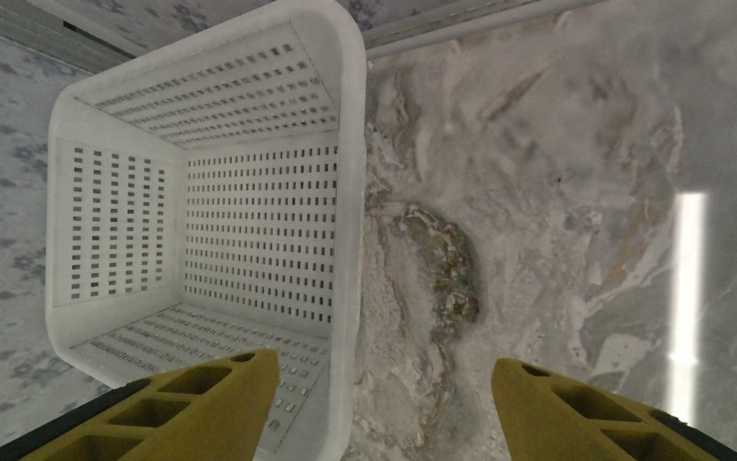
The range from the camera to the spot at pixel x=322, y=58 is 16.3 centimeters.
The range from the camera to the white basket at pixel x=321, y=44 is 15.1 centimeters.
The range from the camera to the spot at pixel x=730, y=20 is 14.7 centimeters.
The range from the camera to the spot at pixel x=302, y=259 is 26.3 centimeters.
